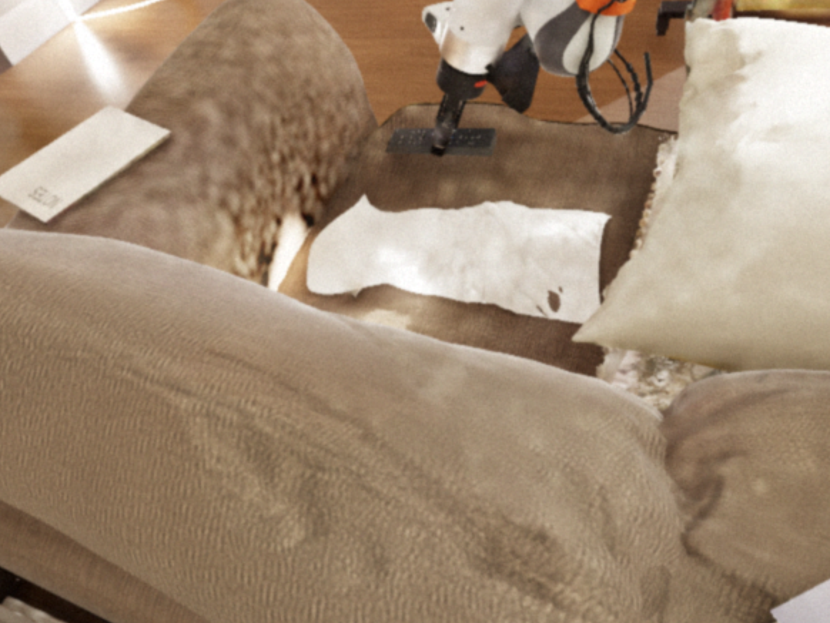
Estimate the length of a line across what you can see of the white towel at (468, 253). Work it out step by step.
Real span ~ 40.2 cm
Endpoints: (318, 236), (598, 268)
Span in the image = sqrt((598 - 318)**2 + (268 - 236)**2) = 282 px
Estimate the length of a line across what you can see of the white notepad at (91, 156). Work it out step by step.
Real span ~ 19.0 cm
Endpoints: (15, 206), (146, 121)
Span in the image = sqrt((146 - 15)**2 + (206 - 121)**2) = 156 px
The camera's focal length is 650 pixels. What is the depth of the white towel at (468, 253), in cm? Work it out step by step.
Depth = focal length * real span / span in the image = 650 * 40.2 / 282 = 92.7 cm
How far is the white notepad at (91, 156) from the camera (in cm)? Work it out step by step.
Depth = focal length * real span / span in the image = 650 * 19.0 / 156 = 79.2 cm
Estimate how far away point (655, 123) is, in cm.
177.9
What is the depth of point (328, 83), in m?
1.037
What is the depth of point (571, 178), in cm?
99.4
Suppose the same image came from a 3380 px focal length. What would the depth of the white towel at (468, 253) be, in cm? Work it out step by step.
Depth = focal length * real span / span in the image = 3380 * 40.2 / 282 = 481.8 cm
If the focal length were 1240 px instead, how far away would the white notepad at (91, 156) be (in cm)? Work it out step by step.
Depth = focal length * real span / span in the image = 1240 * 19.0 / 156 = 151.0 cm
